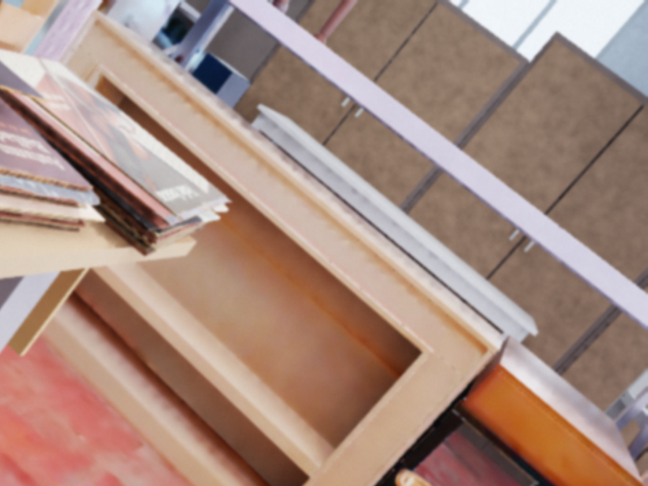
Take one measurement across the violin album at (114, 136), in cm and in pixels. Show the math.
Real span ≈ 32.0 cm
Opposite edges: (9, 50), (205, 210)
Span in the image = √((205 − 9)² + (210 − 50)²) = 253 px
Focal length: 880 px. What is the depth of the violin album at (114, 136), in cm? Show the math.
Distance = focal length × real span ÷ span in the image = 880 × 32.0 ÷ 253 = 111.3 cm
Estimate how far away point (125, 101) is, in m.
2.59
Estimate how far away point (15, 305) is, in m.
0.96
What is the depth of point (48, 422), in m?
2.12
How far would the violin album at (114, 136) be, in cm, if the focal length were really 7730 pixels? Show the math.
Distance = focal length × real span ÷ span in the image = 7730 × 32.0 ÷ 253 = 977.7 cm
